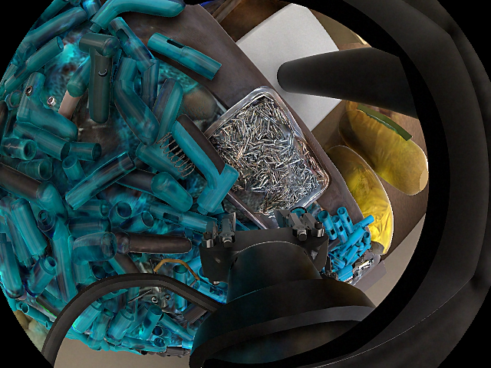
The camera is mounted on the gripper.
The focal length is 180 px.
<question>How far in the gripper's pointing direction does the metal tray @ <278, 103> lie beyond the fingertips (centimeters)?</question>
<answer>Approx. 5.1 centimeters.</answer>
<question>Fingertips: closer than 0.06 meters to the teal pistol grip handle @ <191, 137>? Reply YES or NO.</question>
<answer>NO.</answer>
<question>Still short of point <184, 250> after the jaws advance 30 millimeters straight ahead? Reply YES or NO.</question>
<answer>NO.</answer>
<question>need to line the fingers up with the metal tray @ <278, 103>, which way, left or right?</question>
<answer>For the metal tray @ <278, 103>, it's right.</answer>
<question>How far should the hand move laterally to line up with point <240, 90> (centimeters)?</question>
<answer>It's 1.9 centimeters left.</answer>
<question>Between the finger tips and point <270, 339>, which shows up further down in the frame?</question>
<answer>In the frame, point <270, 339> appears further down.</answer>
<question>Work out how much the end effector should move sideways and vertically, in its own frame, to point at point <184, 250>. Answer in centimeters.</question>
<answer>Go 10.6 centimeters left and 6.7 centimeters down.</answer>
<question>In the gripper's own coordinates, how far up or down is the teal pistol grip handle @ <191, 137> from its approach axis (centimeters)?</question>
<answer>Move the gripper 9.9 centimeters up.</answer>
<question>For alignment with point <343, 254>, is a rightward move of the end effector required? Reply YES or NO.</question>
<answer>YES.</answer>
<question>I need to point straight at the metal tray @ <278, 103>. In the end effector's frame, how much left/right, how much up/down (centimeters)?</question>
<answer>Go 4.1 centimeters right and 16.0 centimeters up.</answer>
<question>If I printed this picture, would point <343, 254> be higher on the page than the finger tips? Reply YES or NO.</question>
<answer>NO.</answer>
